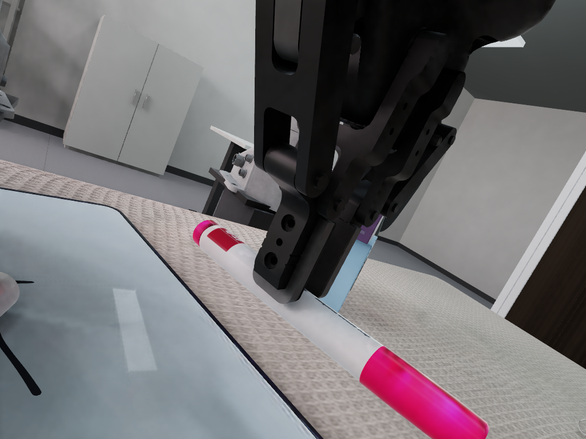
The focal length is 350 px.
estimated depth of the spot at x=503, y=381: 33 centimeters
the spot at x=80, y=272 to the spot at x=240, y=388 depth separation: 3 centimeters
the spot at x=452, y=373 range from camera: 30 centimeters
